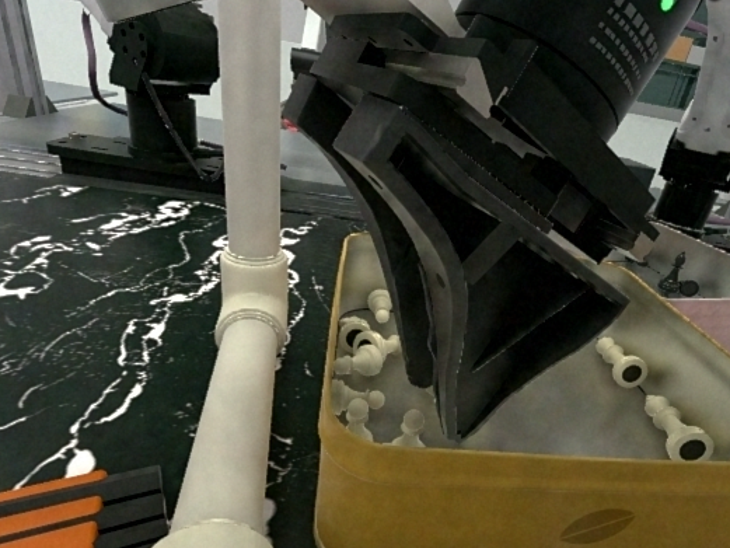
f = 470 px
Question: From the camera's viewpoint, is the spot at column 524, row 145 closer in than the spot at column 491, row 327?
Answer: yes

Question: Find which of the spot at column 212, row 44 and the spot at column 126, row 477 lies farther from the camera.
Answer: spot at column 212, row 44

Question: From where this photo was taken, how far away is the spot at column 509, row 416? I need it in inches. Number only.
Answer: 8.7

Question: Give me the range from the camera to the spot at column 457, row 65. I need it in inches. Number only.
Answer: 3.4

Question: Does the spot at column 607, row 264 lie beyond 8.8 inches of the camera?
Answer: yes

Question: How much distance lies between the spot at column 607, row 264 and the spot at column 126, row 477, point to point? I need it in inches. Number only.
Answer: 11.0

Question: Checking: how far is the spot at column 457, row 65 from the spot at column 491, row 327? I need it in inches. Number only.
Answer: 3.4

